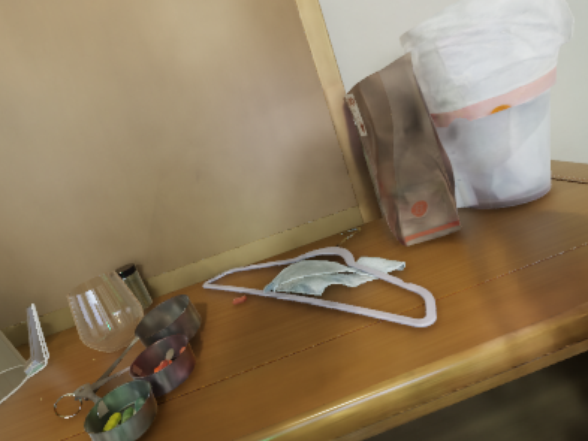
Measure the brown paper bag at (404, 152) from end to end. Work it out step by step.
Physical span ≈ 27.9 cm
Edge pixels: (375, 71), (435, 238)
Span in the image = √((435 - 375)² + (238 - 71)²) = 177 px
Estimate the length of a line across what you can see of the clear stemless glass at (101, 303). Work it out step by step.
Physical span ≈ 12.3 cm
Edge pixels: (89, 279), (123, 346)
Span in the image = √((123 - 89)² + (346 - 279)²) = 75 px
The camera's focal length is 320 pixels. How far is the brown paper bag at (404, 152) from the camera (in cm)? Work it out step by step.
Distance = focal length · physical span / span in the image = 320 · 27.9 / 177 = 50.4 cm
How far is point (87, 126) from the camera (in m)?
0.592
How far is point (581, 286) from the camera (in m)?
0.334
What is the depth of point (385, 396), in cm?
29.3
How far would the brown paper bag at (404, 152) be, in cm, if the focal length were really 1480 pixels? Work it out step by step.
Distance = focal length · physical span / span in the image = 1480 · 27.9 / 177 = 233.3 cm
